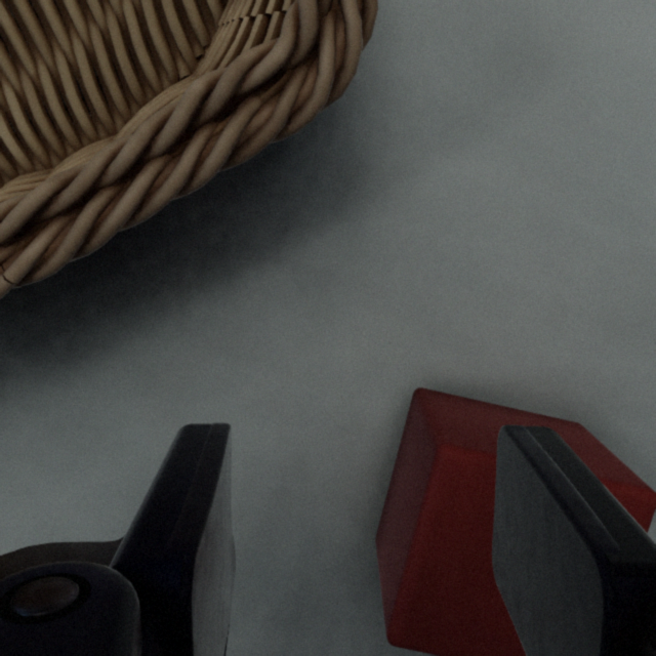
1. Relative to the camera, is pixel (614, 584) farther off than pixel (278, 503)? Answer yes or no.
No
2. Relative to the camera, is pixel (487, 591) farther off than pixel (434, 141)? Answer yes or no.
No
3. What's the spatial distance between pixel (517, 310) and pixel (487, 591) (centimetres)?
7.7
4. How far from the camera would you say pixel (391, 506) is (centimetres)?
18.7
5. What's the depth to pixel (517, 310) (centimetres)?
19.0
6. Camera distance of pixel (361, 526) (centimetres)?
20.3
